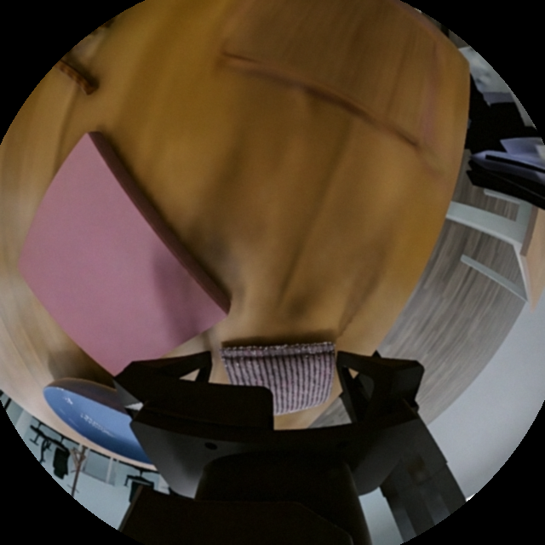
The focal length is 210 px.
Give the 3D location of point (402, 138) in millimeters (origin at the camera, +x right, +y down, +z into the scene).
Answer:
(89, -92, 101)

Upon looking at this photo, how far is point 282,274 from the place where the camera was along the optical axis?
130 millimetres

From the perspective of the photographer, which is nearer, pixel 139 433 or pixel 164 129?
pixel 139 433

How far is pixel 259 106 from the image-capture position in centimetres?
8.6

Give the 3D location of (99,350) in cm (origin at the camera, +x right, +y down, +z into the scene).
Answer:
(-14.3, 6.4, 12.1)

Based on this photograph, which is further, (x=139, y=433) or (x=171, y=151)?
(x=171, y=151)

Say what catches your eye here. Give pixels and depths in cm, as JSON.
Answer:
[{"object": "pink notebook", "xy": [88, 287], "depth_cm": 9.9}]

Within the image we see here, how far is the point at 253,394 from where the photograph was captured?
0.066m

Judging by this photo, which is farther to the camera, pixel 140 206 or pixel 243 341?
pixel 243 341

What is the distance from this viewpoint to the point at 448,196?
0.124 m

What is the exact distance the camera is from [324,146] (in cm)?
10.1

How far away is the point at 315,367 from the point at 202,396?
10.4cm

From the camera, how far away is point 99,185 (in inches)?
3.05

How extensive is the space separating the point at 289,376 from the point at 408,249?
0.446ft

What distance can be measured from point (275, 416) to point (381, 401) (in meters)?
0.182

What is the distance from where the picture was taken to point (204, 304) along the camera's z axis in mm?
117

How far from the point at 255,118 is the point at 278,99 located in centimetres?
1.8

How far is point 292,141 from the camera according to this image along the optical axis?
9.7 centimetres
